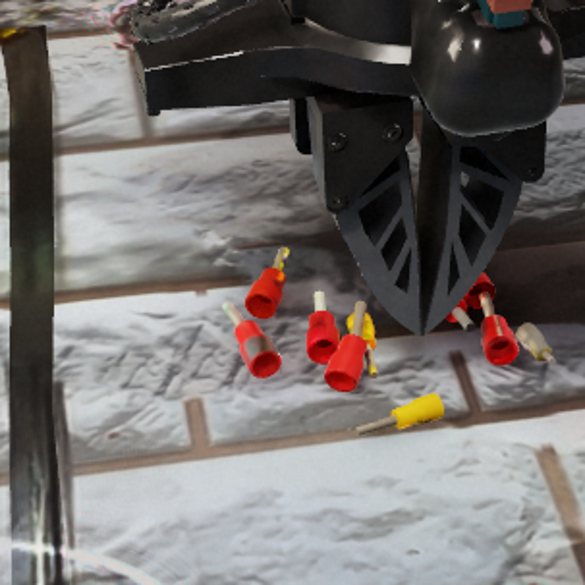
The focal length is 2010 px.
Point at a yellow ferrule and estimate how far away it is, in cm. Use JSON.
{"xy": [433, 408], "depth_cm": 60.4}
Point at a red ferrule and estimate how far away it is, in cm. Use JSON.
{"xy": [497, 333], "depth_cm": 62.7}
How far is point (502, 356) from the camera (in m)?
0.632
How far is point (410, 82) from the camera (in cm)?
51.3
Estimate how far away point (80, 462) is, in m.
0.588
